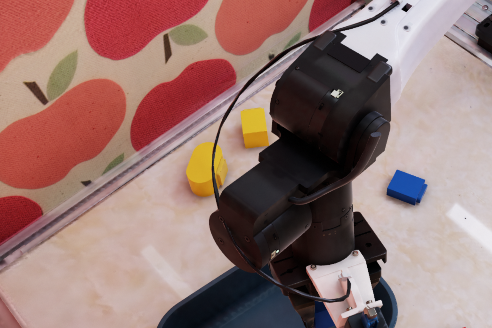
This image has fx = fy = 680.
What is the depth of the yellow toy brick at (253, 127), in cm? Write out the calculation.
Actual size ≈ 5.2 cm
Edges: (251, 108), (256, 146)
Size in the image = √((256 - 251)² + (146 - 108)²) = 38 px
Depth = focal length · actual size / size in the image = 680 · 5.2 / 38 = 93.1 cm
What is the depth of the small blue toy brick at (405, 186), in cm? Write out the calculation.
Actual size ≈ 4.5 cm
Edges: (390, 181), (424, 194)
Size in the image = √((424 - 390)² + (194 - 181)²) = 36 px
Depth = focal length · actual size / size in the image = 680 · 4.5 / 36 = 85.0 cm
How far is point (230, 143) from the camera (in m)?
0.92
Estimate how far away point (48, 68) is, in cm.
77.7
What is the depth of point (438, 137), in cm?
91.0
